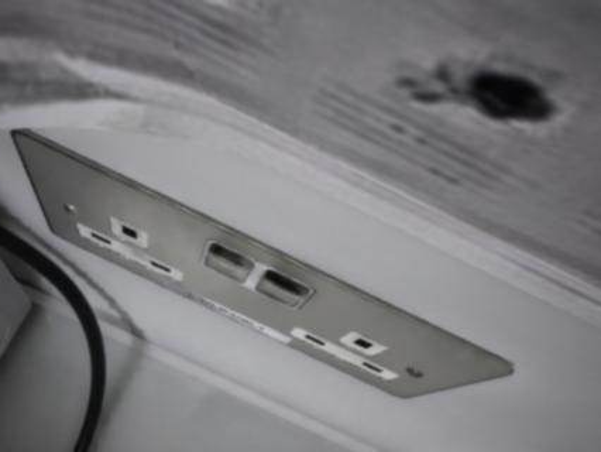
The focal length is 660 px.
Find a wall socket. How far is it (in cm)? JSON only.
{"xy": [138, 221], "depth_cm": 19.0}
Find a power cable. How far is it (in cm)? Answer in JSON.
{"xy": [96, 348], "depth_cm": 31.4}
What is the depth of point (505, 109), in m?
0.088
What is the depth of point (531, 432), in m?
0.229
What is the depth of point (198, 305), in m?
0.262
